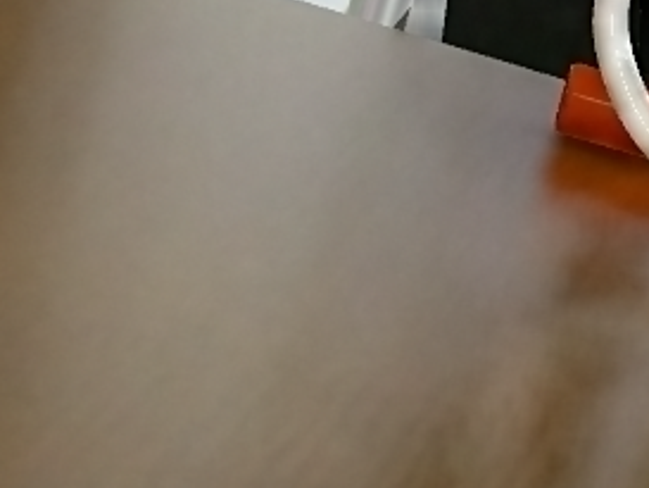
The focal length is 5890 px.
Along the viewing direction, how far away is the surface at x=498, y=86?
1.51 metres.
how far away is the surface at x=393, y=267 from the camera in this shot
1.23 metres.
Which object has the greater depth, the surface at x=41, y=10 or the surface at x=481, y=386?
The surface at x=41, y=10.
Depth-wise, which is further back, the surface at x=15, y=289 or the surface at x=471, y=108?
The surface at x=471, y=108.
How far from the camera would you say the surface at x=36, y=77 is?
1.33 metres.
